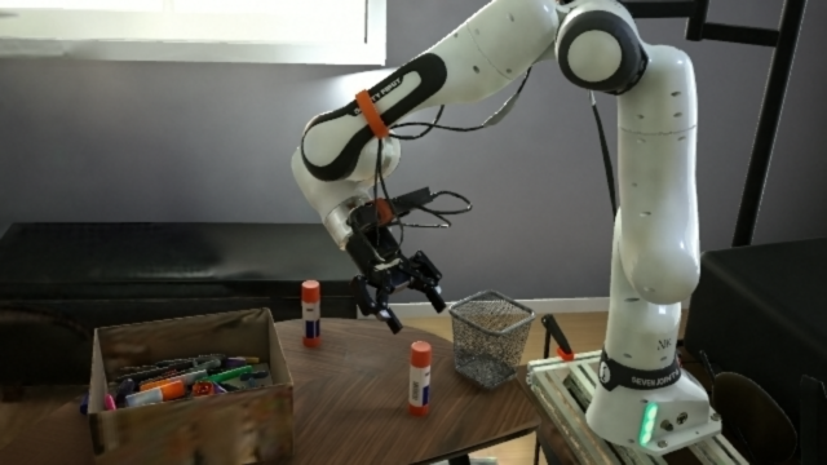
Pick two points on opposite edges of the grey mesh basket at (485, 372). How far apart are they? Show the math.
True span ≈ 13.8 cm
Edges: (469, 382), (498, 293)
Span in pixels = √((498 - 469)² + (382 - 293)²) = 94 px
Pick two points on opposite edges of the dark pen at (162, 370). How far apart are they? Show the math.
True span ≈ 11.1 cm
Edges: (113, 381), (197, 363)
Span in pixels = √((197 - 113)² + (381 - 363)²) = 86 px
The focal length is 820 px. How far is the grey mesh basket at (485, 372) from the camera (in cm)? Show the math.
Depth = focal length × true span / span in pixels = 820 × 13.8 / 94 = 120.4 cm
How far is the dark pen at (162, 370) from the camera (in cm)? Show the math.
Depth = focal length × true span / span in pixels = 820 × 11.1 / 86 = 105.8 cm
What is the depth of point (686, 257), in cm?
113.5
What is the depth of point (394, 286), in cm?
126.2
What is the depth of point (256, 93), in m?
2.988
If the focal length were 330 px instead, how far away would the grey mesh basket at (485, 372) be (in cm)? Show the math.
Depth = focal length × true span / span in pixels = 330 × 13.8 / 94 = 48.4 cm
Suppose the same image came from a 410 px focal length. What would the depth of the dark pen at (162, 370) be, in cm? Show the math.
Depth = focal length × true span / span in pixels = 410 × 11.1 / 86 = 52.9 cm
